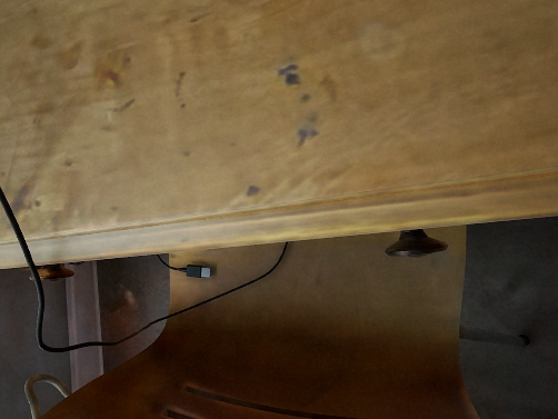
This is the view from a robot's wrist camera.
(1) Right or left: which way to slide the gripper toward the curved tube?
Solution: left
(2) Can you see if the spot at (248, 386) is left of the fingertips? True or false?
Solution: false
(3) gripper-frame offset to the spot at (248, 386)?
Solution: 2.5 centimetres to the right, 26.6 centimetres down and 23.6 centimetres forward
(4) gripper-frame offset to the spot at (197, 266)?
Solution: 3.7 centimetres to the left, 21.9 centimetres down and 38.6 centimetres forward
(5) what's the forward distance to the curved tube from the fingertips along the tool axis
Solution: about 19.8 centimetres
